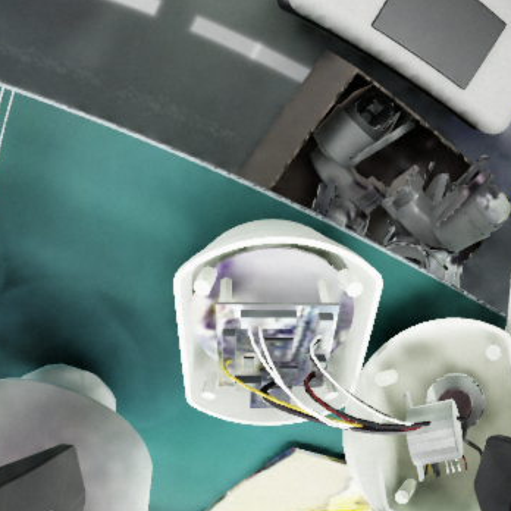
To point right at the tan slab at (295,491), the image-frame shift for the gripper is down.
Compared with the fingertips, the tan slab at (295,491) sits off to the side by 3 centimetres right.
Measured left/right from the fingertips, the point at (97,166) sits 6 centimetres left.
